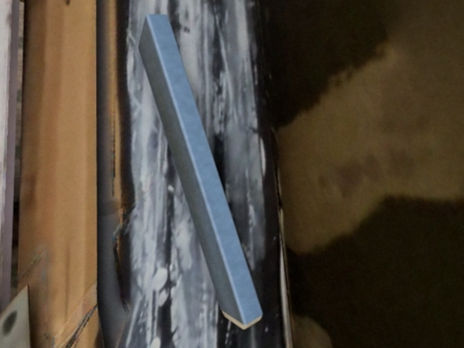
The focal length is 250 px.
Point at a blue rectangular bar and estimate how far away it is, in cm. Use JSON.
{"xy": [161, 55], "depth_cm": 16.9}
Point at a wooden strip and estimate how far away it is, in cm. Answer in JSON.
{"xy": [56, 170], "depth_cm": 14.8}
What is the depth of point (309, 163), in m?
0.207
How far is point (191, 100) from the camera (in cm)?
17.3
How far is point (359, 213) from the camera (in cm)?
16.9
